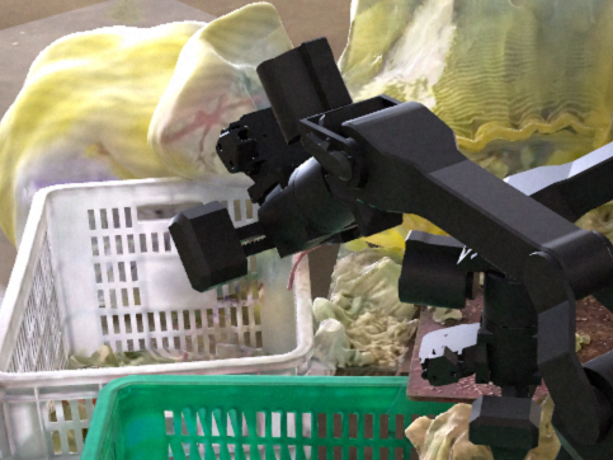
Query: What's the length of the vector from the white crate at x=26, y=358 to the surface at x=46, y=217?
(A) 0.13m
(B) 0.06m
(C) 0.28m
(D) 0.60m
Result: (C) 0.28m
Query: How far does the camera sit from the surface at x=187, y=364?
(A) 2.96m
(B) 1.71m
Result: (B) 1.71m
Query: How far off is the white crate at x=26, y=358 from whoever took this picture?
(A) 0.98m
(B) 1.90m
(C) 7.14m
(D) 3.68m
Result: (B) 1.90m
Query: How far does the surface at x=46, y=217 lie from the point of view of this shot?
(A) 4.63m
(B) 10.11m
(C) 2.12m
Result: (C) 2.12m
